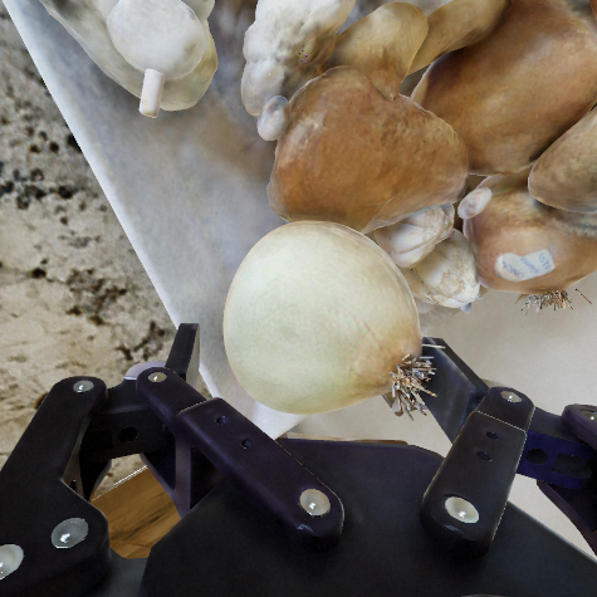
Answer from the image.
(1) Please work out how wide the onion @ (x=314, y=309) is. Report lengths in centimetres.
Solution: about 7.6 cm
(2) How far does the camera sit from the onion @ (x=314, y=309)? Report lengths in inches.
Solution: about 5.7 in
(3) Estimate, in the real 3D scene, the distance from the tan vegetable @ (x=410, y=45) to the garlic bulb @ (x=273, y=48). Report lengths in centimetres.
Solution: about 5.6 cm
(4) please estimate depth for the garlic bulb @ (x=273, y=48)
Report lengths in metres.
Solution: about 0.146 m
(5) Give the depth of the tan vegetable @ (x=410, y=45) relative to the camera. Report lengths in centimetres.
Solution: about 15.8 cm
